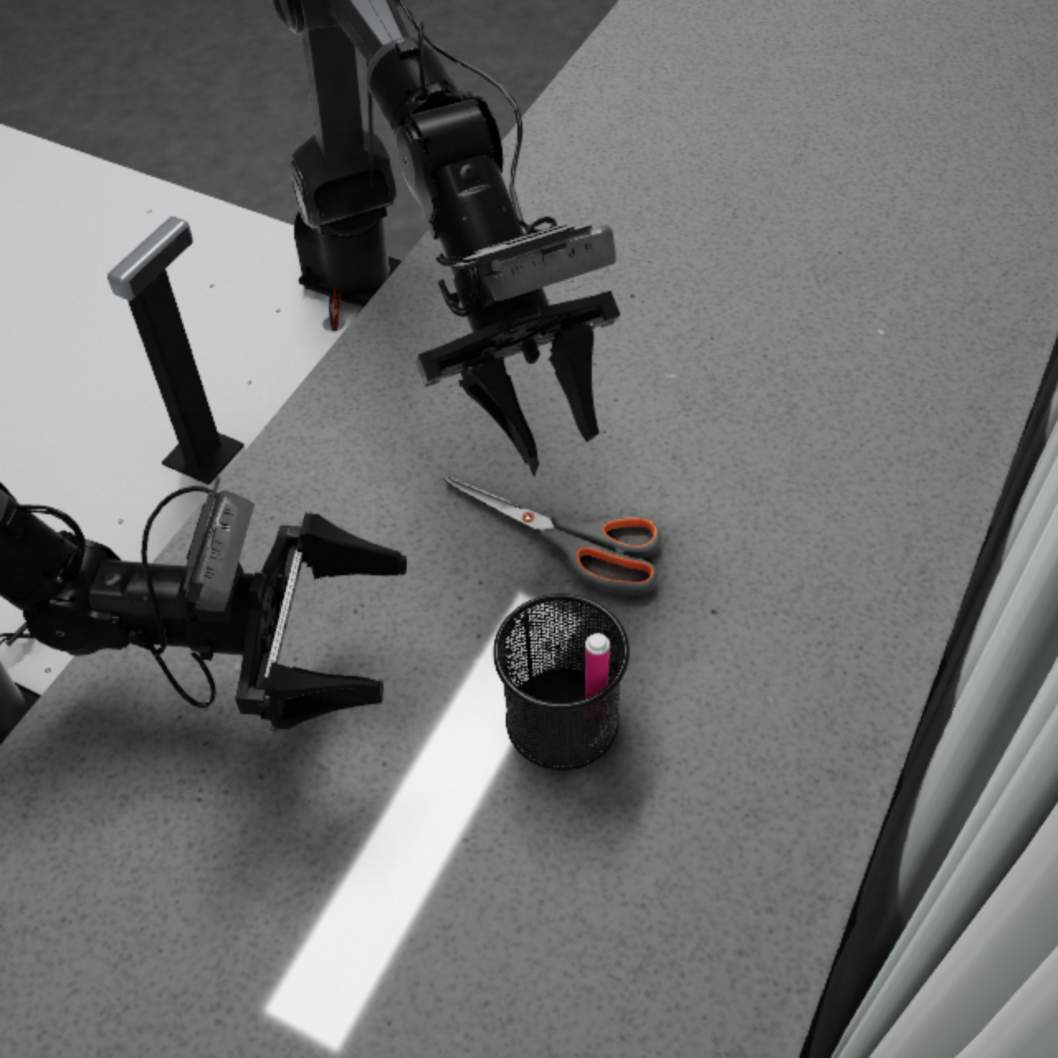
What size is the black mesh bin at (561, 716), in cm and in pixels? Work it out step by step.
Real size: about 13.0 cm
Edge pixels: (561, 593), (561, 769)
Size in pixels = 769 - 593 = 176 px
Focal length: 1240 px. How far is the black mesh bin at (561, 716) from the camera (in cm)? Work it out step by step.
Depth = focal length * real size / size in pixels = 1240 * 13.0 / 176 = 91.6 cm
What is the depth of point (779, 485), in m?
1.052
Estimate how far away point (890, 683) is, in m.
0.932
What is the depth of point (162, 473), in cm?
123.6
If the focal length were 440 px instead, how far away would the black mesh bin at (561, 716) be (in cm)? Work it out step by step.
Depth = focal length * real size / size in pixels = 440 * 13.0 / 176 = 32.5 cm
